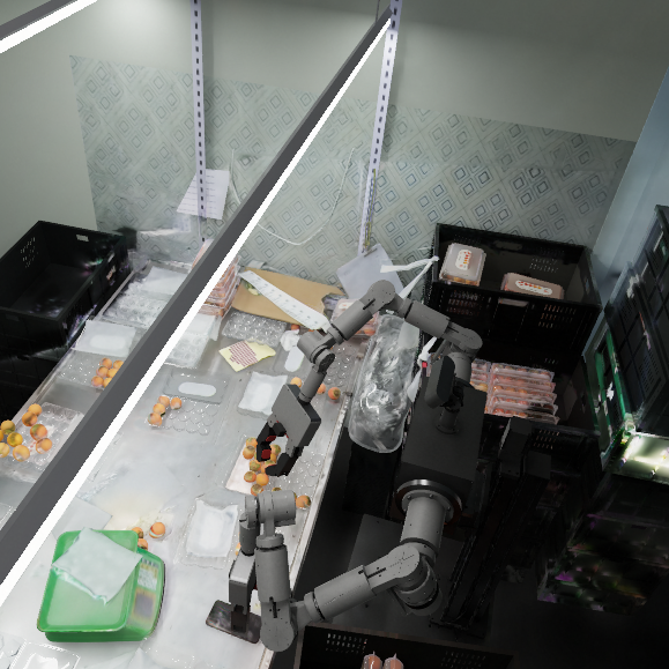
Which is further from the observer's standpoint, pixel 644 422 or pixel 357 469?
pixel 357 469

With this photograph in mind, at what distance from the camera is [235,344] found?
107.54 inches

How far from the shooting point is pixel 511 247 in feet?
8.94

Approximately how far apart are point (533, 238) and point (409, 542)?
1.52m

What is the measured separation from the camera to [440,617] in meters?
2.29

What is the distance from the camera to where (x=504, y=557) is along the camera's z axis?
204.0 cm

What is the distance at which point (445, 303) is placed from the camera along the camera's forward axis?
2490mm

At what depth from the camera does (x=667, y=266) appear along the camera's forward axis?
212.3 cm

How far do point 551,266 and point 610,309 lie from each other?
1.138 feet

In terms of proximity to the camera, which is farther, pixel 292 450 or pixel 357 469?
pixel 357 469

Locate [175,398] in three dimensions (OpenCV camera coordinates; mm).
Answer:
(-572, 227, 2437)

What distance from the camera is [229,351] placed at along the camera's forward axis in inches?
106.23

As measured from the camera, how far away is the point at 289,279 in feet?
9.64

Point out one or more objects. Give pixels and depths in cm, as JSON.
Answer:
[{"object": "brown cardboard sheet", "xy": [312, 296], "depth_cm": 288.8}, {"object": "pale rectangular sheet", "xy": [111, 571], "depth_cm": 186.4}]

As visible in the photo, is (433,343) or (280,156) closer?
(280,156)

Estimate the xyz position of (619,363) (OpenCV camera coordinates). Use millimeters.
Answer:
(975, 98, 2319)

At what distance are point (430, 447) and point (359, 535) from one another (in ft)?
3.01

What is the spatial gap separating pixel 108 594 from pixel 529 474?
1.16m
